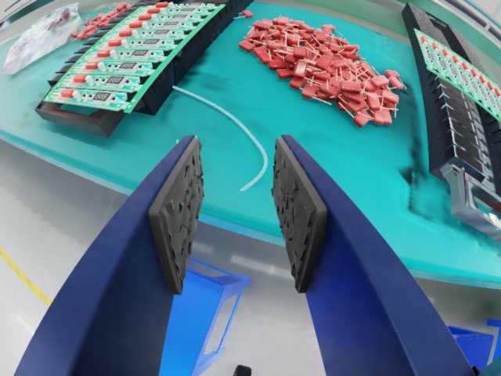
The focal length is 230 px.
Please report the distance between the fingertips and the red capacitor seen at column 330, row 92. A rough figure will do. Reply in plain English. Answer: About 12 cm.
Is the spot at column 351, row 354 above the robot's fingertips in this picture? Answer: No.
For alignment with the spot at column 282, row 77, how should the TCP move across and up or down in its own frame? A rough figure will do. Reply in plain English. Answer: The sideways and vertical offset from the gripper's axis to the spot at column 282, row 77 is 4 cm to the right and 3 cm up.
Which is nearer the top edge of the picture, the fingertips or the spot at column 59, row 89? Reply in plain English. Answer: The spot at column 59, row 89 is nearer the top of the picture than the fingertips.
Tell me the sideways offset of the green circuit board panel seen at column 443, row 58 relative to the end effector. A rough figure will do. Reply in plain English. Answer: It comes to 24 cm to the right.
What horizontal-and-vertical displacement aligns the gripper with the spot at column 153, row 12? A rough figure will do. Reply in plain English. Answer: Move the gripper 9 cm to the left and 12 cm up.
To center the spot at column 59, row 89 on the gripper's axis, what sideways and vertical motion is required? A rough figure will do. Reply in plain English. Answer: The in-plane displacement from the gripper axis to the spot at column 59, row 89 amounts to 16 cm to the left and 5 cm up.
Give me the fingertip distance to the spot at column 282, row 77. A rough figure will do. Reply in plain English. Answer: The fingertips are 12 cm from the spot at column 282, row 77.
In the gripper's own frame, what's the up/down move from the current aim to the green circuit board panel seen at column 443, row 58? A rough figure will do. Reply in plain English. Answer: Roughly 9 cm up.
